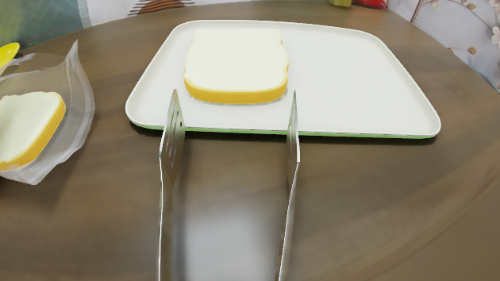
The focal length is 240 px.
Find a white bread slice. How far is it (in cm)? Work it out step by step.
Location: (251, 51)
Opposite edges: (184, 66), (288, 66)
Span in pixels = 288 - 184 = 104 px
Physical span ≈ 10.4 cm
Depth = focal length * physical span / span in pixels = 240 * 10.4 / 104 = 24.0 cm
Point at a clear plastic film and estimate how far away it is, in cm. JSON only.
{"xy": [78, 136], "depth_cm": 18.3}
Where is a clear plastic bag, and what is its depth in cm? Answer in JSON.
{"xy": [20, 78], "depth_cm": 22.8}
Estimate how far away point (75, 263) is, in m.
0.112
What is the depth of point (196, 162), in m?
0.173
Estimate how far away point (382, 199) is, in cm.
14.9
